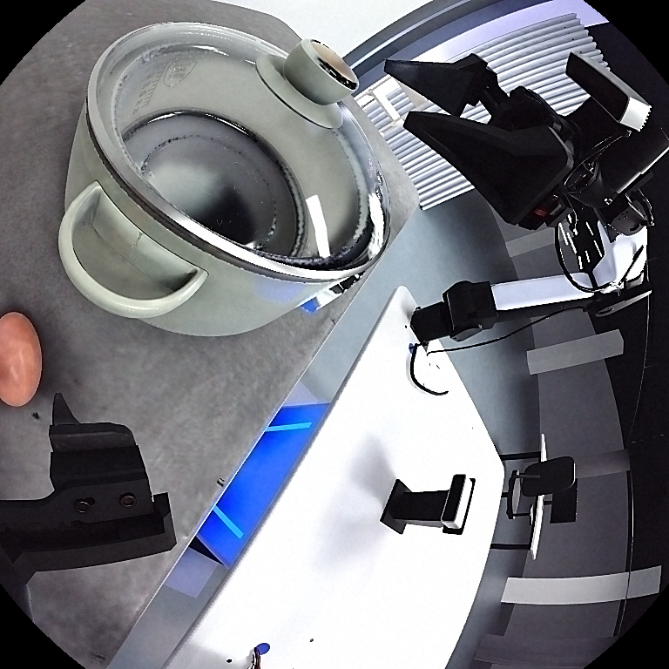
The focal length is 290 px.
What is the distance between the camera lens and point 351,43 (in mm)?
828

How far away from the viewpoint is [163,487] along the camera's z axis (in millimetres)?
169

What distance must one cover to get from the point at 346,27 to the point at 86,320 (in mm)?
1355

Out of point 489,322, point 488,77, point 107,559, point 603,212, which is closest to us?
point 107,559

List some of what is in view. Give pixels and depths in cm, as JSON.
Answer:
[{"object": "clear glass lid", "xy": [208, 170], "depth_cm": 9.0}]

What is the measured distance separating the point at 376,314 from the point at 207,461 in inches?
65.54

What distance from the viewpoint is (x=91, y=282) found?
74 millimetres

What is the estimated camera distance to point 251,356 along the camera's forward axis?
0.26 metres

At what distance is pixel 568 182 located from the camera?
0.14 m

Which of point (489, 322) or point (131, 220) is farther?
point (489, 322)

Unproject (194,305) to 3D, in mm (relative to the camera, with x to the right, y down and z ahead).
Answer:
(-75, -16, 141)

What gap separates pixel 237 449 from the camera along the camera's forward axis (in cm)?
22.4

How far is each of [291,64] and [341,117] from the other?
2.09 inches

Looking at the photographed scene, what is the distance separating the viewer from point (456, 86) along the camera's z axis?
147 millimetres

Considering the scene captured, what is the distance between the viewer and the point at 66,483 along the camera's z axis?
4.3 centimetres

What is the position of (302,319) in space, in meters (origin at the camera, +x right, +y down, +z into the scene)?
(-0.035, -0.017, 0.314)

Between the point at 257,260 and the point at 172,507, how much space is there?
19.7 cm

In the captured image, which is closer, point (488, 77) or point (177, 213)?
point (177, 213)
